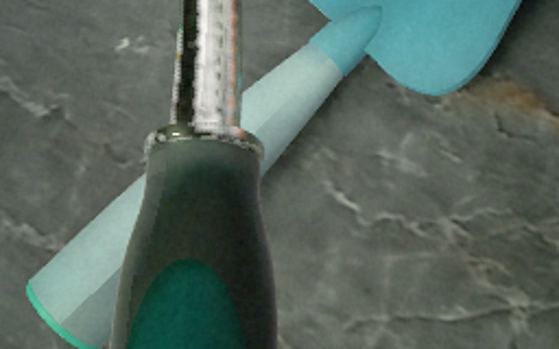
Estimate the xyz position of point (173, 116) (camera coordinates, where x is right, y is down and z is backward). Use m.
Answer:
(-0.014, -0.007, -0.120)

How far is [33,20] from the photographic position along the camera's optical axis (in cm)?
33.1

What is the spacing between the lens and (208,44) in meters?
0.122

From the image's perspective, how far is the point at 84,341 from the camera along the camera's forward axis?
0.821ft

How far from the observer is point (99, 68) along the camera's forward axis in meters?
0.309

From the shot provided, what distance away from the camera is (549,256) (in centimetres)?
22.0

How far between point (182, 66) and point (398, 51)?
0.445 ft

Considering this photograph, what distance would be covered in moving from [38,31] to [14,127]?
0.117ft

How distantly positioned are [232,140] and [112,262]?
140 millimetres

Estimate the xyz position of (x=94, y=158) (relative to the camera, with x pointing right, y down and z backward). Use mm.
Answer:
(-59, -5, -298)

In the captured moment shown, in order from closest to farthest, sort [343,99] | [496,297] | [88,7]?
1. [496,297]
2. [343,99]
3. [88,7]

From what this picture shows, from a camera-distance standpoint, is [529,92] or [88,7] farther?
[88,7]

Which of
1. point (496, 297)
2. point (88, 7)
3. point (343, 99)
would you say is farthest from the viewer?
point (88, 7)

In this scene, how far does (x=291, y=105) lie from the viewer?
250mm

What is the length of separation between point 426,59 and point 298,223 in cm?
5.6

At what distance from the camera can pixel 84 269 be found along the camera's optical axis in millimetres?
247

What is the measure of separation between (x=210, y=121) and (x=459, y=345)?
128 mm

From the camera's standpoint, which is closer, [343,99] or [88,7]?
[343,99]

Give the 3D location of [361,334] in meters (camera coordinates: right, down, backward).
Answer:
(0.021, 0.041, -0.237)

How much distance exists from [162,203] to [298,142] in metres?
0.154

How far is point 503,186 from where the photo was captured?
231 millimetres

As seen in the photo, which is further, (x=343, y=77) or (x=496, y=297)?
(x=343, y=77)

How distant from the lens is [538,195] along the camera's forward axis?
0.741 feet
